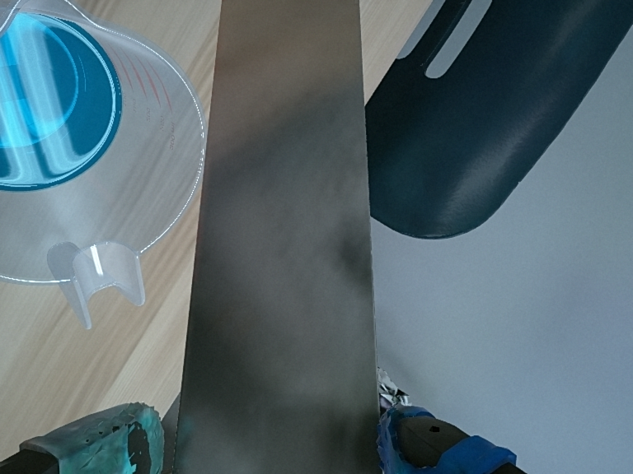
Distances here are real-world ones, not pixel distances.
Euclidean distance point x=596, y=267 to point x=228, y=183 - 1109 millimeters
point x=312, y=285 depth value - 113 millimeters
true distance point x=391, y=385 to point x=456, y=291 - 336 millimeters
